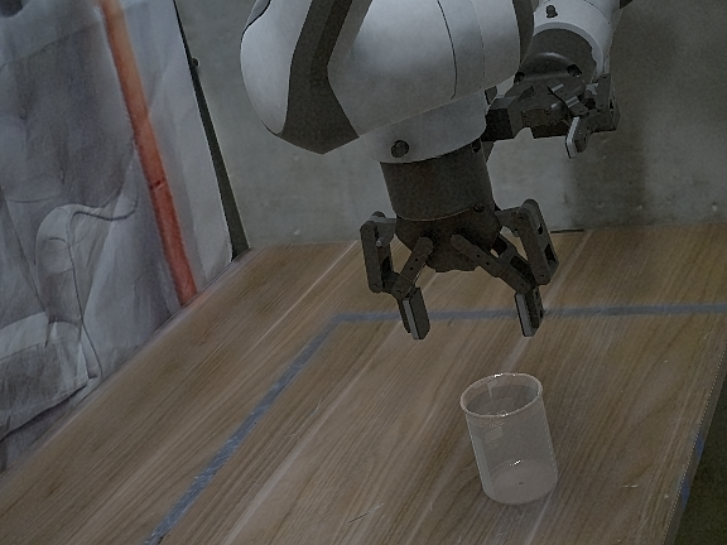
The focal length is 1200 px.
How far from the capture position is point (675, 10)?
1.376 metres

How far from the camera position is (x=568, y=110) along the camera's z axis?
1.125 metres

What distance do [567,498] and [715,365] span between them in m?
0.242

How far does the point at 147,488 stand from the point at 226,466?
83 mm

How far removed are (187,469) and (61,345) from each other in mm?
277

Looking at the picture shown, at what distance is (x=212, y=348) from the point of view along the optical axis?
149.2cm

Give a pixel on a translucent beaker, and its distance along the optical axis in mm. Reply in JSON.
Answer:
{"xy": [506, 452], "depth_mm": 1021}

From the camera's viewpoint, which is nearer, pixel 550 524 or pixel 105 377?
pixel 550 524

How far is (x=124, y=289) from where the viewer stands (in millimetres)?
1533

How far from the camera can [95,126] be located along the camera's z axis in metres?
1.486

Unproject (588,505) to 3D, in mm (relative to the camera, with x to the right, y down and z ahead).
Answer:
(193, 199, 1022)

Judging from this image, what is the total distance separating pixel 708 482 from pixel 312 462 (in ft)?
2.279

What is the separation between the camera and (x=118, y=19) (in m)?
1.520

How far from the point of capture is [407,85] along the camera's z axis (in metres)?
0.707

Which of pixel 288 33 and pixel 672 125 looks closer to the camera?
pixel 288 33

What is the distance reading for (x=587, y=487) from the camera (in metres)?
1.045

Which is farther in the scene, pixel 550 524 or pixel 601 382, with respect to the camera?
pixel 601 382

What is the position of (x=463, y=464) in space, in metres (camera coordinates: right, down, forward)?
(0.094, 0.181, 1.125)
